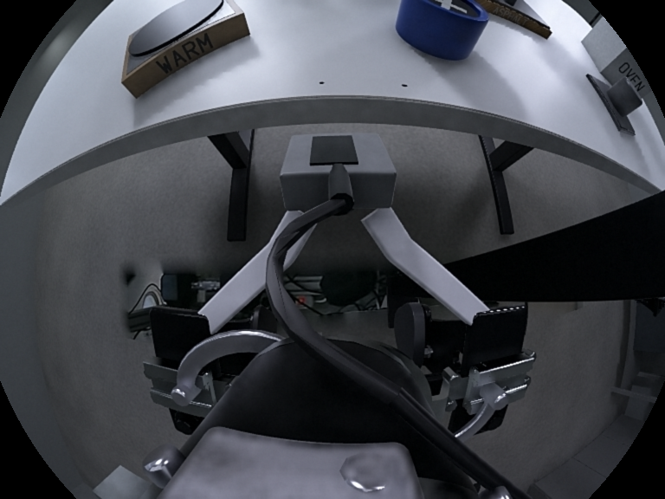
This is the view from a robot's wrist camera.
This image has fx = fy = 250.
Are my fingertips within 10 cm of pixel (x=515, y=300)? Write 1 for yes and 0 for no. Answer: 0
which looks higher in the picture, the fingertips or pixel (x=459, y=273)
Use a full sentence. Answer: In the picture, pixel (x=459, y=273) appears higher than the fingertips.
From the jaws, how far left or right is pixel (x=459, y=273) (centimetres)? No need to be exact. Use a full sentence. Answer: The horizontal offset in the image from the tool tip to pixel (x=459, y=273) is 18 cm right.
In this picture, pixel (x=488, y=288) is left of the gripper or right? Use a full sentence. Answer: Relative to the gripper, pixel (x=488, y=288) is on the right.
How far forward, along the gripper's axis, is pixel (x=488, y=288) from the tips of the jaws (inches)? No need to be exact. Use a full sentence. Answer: The forward distance from the fingertips along the approach axis to pixel (x=488, y=288) is 3 in.
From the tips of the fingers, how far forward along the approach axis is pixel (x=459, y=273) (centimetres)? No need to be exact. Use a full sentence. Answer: Along the gripper's pointing direction, pixel (x=459, y=273) lies ahead of the fingertips by 16 cm.
